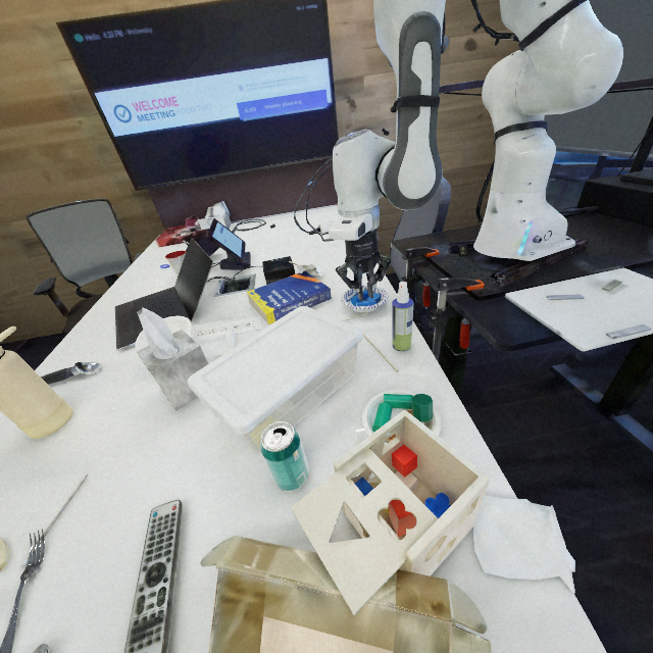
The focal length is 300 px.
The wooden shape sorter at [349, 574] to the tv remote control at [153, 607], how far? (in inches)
11.5

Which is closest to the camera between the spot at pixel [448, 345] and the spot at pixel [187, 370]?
spot at pixel [187, 370]

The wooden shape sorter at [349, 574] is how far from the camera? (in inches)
12.5

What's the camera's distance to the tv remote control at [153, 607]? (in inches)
15.8

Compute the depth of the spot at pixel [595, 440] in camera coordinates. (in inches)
50.9

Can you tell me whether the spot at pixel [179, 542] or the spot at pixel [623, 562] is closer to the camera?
spot at pixel [179, 542]

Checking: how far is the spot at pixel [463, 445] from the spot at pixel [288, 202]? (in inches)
73.3

